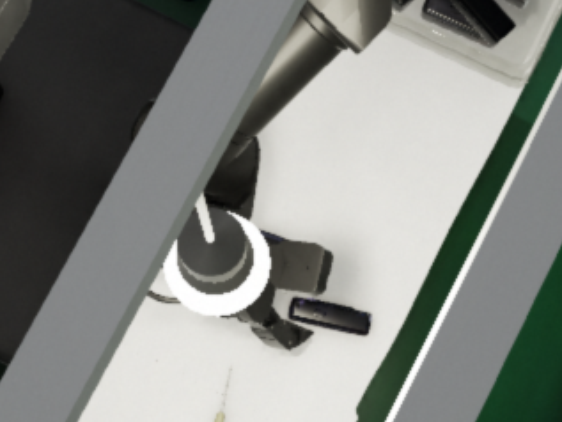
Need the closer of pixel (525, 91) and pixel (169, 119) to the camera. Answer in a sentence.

Looking at pixel (525, 91) and pixel (169, 119), the camera sits closer to pixel (169, 119).

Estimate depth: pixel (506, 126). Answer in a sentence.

From where the picture was taken, pixel (506, 126) is about 56.0 inches away.

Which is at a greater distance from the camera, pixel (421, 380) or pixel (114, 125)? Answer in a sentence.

In terms of distance to the camera, between pixel (421, 380) and pixel (114, 125) the larger belongs to pixel (114, 125).

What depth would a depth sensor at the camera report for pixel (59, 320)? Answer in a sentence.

As far as I can tell, pixel (59, 320) is 19.0 inches from the camera.

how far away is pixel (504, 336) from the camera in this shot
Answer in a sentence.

Pixel (504, 336) has a depth from the camera of 19.1 inches.

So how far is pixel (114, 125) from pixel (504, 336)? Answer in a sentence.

Pixel (114, 125) and pixel (504, 336) are 55.3 inches apart.

